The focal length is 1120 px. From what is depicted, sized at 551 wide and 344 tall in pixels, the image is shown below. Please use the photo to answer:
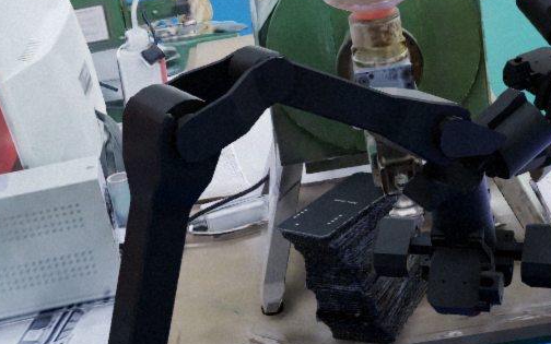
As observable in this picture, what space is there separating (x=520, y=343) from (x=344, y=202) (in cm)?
23.7

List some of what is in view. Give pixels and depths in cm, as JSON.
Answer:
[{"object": "white power supply box", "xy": [1, 277], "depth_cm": 129.2}, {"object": "white monitor", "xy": [14, 30], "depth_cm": 137.3}]

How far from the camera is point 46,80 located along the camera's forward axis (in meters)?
1.37

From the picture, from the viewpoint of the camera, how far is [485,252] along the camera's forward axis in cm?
104.7

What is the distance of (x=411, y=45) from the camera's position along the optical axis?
45.76 inches

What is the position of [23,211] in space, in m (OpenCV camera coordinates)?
(-0.284, 0.044, 1.264)

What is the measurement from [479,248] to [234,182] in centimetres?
64.4

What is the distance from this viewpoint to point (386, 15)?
110.0 cm

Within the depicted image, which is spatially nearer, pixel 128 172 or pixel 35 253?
pixel 128 172

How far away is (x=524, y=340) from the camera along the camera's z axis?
1194 millimetres

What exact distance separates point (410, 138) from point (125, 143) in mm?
244

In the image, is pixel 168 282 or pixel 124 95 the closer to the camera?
pixel 168 282

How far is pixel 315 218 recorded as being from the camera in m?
1.20

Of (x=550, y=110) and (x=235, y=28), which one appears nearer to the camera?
(x=550, y=110)

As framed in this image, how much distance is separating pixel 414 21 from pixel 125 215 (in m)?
0.49

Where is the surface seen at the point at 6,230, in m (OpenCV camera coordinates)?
(-0.306, 0.067, 1.270)

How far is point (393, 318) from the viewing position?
119.6cm

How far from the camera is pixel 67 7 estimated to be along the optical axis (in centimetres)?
157.1
